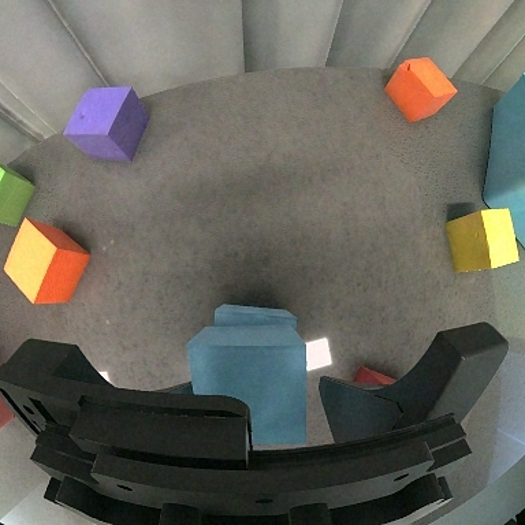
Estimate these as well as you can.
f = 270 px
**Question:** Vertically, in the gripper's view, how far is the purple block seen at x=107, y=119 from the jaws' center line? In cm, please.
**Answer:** 17 cm up

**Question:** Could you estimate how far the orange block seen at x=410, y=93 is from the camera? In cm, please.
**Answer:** 24 cm

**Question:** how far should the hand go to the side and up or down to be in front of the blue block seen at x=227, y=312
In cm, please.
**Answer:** 2 cm to the left / 2 cm up

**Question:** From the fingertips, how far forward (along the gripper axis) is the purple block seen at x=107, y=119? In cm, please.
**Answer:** 13 cm

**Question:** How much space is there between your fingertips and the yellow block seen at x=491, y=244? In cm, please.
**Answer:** 25 cm

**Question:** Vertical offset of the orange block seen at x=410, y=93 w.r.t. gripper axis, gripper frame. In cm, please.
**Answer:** 22 cm up

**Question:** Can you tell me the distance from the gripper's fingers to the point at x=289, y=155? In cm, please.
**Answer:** 22 cm

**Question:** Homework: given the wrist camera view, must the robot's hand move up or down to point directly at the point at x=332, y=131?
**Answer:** up

